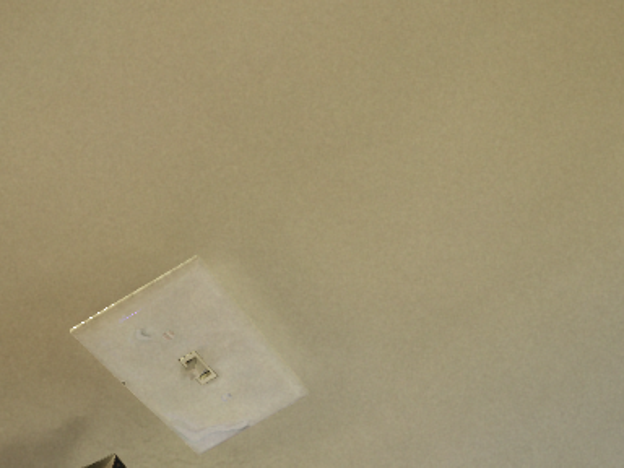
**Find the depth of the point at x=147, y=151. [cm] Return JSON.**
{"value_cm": 38.3}

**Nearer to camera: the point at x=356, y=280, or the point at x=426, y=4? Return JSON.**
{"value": "point at x=426, y=4"}

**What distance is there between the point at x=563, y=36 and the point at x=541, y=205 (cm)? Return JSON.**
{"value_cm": 9.9}

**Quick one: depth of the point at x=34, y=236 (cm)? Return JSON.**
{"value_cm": 39.4}

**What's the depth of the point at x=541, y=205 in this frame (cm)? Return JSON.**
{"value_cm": 45.7}

